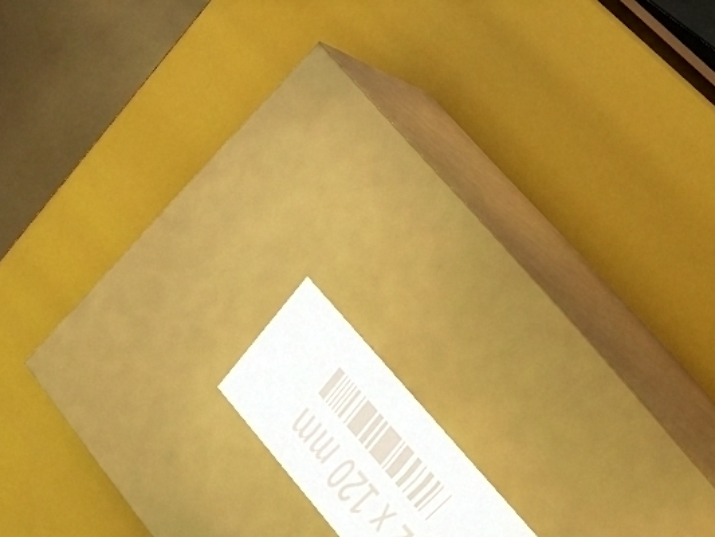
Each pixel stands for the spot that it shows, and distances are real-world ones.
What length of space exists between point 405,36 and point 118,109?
302mm

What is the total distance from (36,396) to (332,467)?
0.110 m

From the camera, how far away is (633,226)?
63.2cm

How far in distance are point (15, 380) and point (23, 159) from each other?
0.262 metres

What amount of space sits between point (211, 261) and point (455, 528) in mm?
76

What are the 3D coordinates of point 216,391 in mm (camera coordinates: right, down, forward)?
(-25, 22, 619)

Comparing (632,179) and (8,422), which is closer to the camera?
(632,179)

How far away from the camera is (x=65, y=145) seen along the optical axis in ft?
3.141

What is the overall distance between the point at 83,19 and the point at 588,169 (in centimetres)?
32.3

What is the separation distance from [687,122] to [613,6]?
52mm

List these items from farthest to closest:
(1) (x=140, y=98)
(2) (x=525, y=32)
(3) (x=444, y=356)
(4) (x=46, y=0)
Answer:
(4) (x=46, y=0), (1) (x=140, y=98), (2) (x=525, y=32), (3) (x=444, y=356)

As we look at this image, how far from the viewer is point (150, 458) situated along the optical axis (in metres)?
0.623

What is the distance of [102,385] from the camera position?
2.075 feet

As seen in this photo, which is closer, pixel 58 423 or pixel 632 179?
pixel 632 179

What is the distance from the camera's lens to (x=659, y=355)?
612mm

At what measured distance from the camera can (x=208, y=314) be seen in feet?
2.050

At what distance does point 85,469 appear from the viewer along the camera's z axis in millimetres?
683

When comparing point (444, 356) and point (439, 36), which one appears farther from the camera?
point (439, 36)

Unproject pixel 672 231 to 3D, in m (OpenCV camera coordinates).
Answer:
(0.058, -0.007, 0.628)

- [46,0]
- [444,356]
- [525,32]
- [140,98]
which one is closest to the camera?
[444,356]

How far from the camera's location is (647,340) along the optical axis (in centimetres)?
61.5

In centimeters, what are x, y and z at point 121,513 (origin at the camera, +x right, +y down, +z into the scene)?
(-4.7, 4.8, 67.6)

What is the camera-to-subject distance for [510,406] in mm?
588
